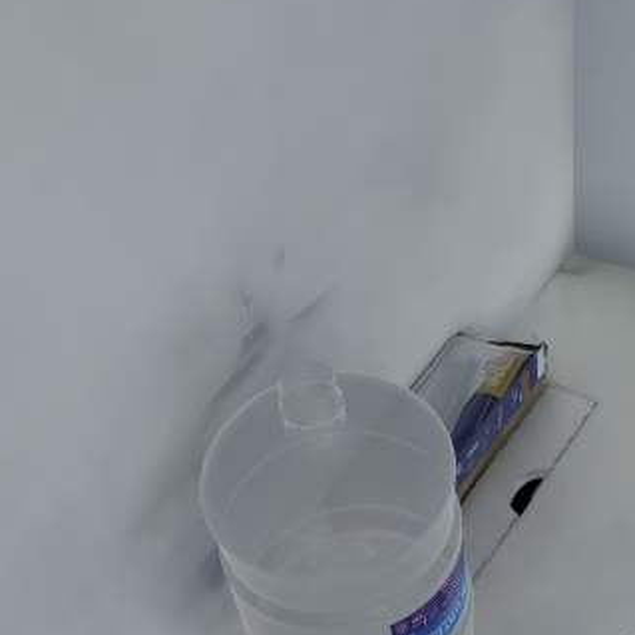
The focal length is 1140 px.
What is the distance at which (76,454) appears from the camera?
3.434ft

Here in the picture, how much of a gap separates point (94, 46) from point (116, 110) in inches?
2.31

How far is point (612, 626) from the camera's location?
4.465ft

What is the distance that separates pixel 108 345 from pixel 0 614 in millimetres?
261

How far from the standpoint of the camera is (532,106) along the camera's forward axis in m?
1.619

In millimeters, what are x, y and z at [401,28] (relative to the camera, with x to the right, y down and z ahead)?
(94, -321, 1286)

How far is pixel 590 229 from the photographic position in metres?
1.863

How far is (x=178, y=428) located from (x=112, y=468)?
9.2 centimetres

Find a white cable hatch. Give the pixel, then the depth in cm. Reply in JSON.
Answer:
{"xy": [558, 409], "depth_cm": 165.0}

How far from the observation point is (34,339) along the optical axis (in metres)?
0.965

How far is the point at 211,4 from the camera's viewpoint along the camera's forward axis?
3.369 ft

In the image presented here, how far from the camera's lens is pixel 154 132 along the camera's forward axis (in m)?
1.012

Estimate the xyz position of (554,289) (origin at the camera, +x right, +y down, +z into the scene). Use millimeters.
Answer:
(388, -45, 1853)

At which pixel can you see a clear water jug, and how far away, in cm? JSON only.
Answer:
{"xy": [311, 476], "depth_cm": 107.9}

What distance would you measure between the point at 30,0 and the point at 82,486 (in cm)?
44.0

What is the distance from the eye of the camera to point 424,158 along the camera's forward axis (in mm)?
1412
